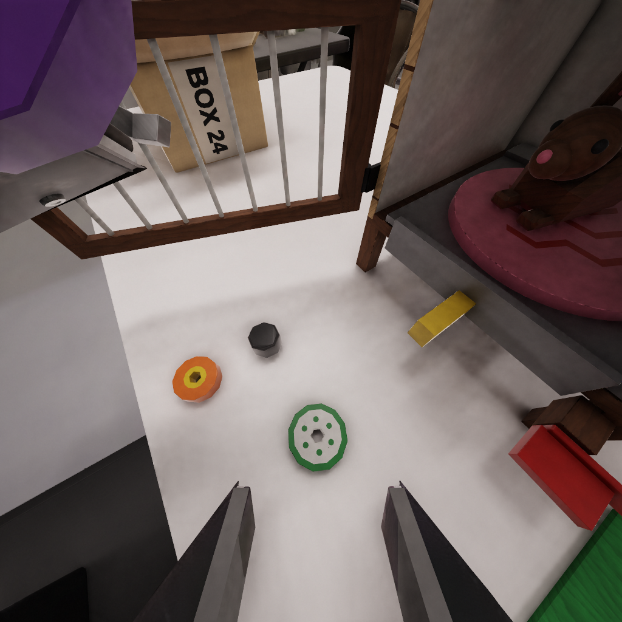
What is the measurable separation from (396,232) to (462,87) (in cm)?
8.3

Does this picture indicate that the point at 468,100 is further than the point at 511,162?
No

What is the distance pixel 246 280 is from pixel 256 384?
9.9cm

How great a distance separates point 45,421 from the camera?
0.882 m

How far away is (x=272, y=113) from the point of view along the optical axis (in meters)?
0.408

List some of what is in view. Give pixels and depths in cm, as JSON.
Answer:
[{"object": "rabbit", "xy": [552, 186], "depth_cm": 12.5}, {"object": "black cylinder", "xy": [263, 339], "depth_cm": 16.1}, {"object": "green white disc", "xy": [312, 420], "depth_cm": 14.2}, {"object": "orange disc", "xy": [194, 393], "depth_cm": 15.0}, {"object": "hutch", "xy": [501, 112], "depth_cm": 16.7}]

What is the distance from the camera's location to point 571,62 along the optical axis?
16.2cm

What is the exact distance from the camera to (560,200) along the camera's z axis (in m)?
0.124

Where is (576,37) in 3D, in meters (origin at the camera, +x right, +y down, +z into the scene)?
(0.183, -0.189, 0.154)

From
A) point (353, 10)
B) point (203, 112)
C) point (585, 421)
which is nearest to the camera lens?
point (353, 10)

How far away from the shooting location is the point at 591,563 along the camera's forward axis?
113 millimetres

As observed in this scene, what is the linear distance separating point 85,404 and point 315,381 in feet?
4.052

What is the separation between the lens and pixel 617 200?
5.25 inches

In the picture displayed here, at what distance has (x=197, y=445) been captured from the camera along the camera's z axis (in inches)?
5.66

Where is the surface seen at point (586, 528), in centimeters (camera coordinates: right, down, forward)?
(11.4, 9.0, 9.2)

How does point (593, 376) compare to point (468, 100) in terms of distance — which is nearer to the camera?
point (593, 376)

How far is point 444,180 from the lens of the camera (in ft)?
0.618

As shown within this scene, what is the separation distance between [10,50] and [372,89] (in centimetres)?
13.7
